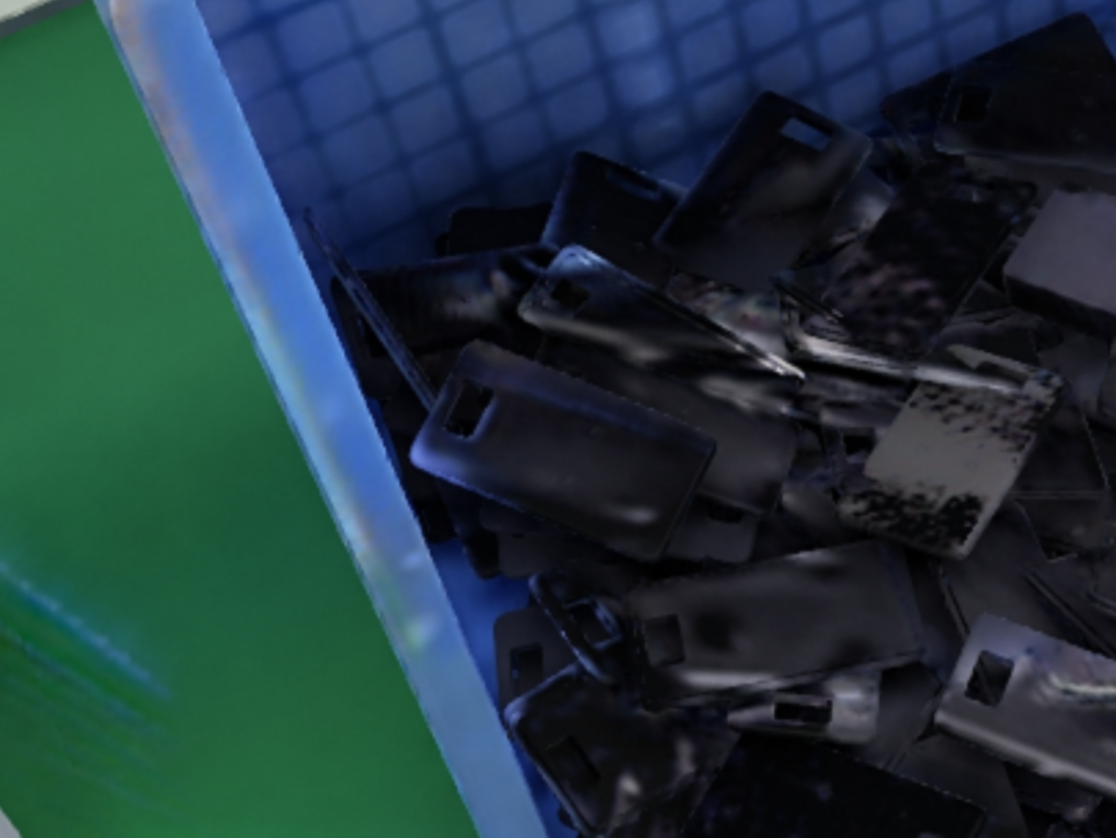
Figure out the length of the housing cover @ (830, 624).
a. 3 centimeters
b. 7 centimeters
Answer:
b
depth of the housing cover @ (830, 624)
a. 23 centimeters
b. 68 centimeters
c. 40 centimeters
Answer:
b
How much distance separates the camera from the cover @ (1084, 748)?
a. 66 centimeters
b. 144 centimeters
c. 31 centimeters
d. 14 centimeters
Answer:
a
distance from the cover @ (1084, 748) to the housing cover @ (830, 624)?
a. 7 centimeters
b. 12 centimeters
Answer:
a
